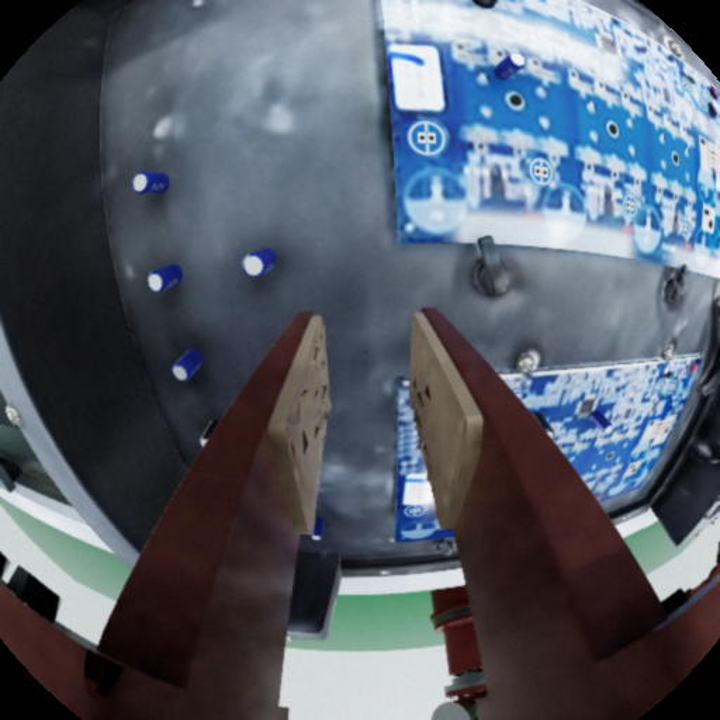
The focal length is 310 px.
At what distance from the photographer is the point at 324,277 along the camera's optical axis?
0.082m

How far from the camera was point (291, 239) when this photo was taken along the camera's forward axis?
78 mm

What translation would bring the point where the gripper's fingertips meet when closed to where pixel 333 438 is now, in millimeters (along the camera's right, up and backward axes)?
(-11, -28, -35)

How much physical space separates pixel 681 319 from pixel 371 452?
148 millimetres

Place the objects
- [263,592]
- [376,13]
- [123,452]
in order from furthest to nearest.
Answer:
[123,452] > [376,13] > [263,592]

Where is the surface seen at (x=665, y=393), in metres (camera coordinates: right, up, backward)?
(0.148, -0.016, -0.100)

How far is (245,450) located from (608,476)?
0.592 ft

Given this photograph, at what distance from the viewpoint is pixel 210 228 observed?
0.246ft

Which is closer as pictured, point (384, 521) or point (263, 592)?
point (263, 592)

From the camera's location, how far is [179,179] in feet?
0.223

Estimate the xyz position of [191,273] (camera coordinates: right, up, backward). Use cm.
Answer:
(-4.9, 2.5, -8.1)

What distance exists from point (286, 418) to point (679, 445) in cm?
23.0

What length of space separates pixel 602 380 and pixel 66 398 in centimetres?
17.7

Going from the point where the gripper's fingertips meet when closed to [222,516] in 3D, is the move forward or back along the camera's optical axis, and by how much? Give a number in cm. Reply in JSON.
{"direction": "back", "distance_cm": 5.1}

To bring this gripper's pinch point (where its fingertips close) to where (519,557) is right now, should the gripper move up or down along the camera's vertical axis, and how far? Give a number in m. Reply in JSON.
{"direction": "down", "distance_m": 0.018}

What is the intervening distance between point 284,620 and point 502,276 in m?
0.086

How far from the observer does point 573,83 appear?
0.166ft

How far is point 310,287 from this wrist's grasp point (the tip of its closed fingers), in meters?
0.027

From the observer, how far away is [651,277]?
78 millimetres

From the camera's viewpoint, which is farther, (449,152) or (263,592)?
(449,152)

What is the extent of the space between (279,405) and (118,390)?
0.269 feet

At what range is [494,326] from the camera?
0.088m

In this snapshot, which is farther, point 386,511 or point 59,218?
point 386,511

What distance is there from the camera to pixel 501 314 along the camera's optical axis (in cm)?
8.7

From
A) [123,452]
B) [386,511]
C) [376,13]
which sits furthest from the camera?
[386,511]

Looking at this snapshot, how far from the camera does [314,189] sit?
71 millimetres

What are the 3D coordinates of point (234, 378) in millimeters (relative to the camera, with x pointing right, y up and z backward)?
(-41, -6, -97)
